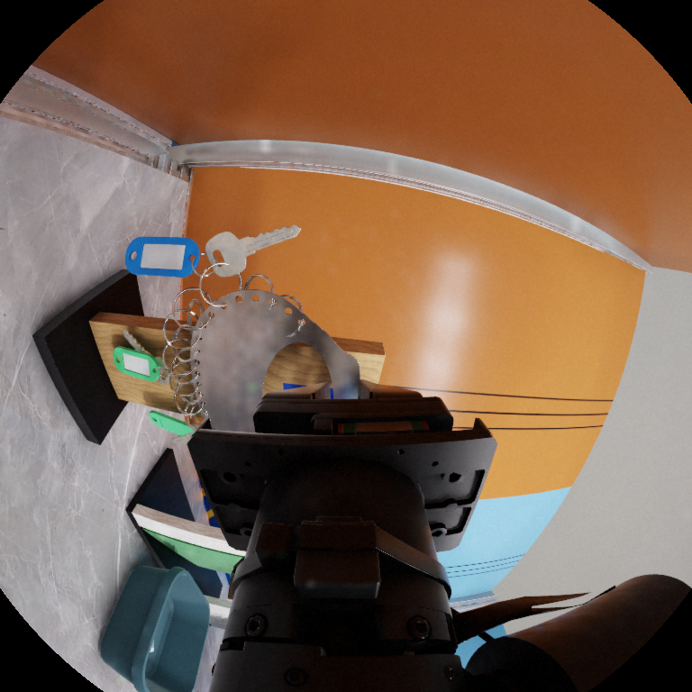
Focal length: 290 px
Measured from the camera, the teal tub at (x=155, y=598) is 186 millimetres away.
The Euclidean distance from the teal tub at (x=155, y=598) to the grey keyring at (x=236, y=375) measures 301 millimetres.
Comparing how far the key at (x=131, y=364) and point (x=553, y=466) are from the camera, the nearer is the key at (x=131, y=364).
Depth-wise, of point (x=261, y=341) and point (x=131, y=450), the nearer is point (x=261, y=341).
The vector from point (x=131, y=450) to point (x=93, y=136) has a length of 363 millimetres.
